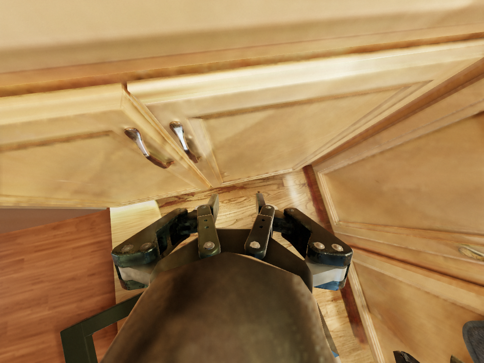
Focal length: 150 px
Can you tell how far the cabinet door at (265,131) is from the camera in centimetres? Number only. 27.3
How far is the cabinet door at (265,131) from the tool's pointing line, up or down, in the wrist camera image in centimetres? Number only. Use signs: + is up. 8.7
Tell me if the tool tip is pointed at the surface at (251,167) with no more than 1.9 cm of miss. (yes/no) no
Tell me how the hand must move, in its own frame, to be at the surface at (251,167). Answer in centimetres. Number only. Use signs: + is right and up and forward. 3.9, -2.1, 33.0
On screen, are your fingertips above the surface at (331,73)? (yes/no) no
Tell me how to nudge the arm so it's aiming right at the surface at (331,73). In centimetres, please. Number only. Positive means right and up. 10.4, 14.3
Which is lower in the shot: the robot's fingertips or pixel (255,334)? pixel (255,334)
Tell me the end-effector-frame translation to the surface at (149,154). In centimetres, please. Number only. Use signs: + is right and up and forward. -11.9, 5.3, 2.8
